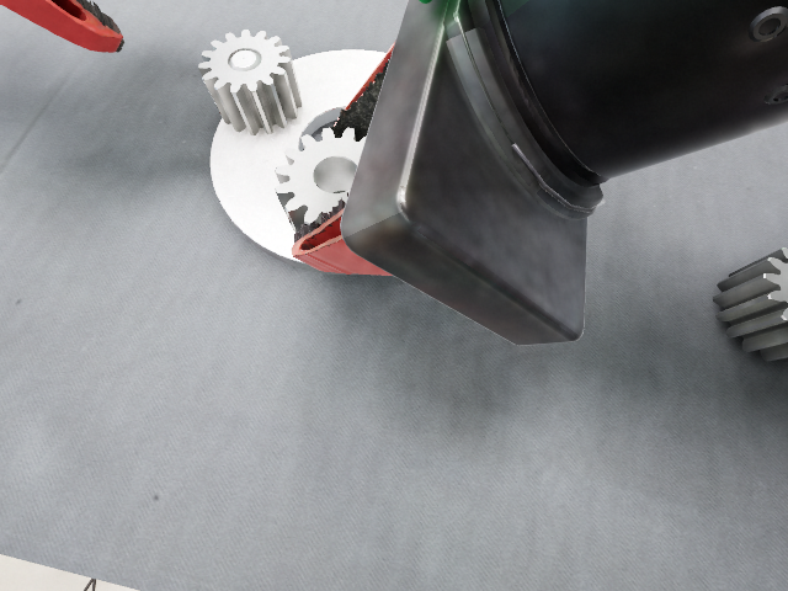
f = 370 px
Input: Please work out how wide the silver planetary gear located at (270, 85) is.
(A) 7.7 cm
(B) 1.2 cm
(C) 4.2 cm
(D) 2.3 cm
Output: C
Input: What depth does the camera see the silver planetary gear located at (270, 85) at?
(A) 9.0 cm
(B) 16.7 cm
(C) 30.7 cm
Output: B
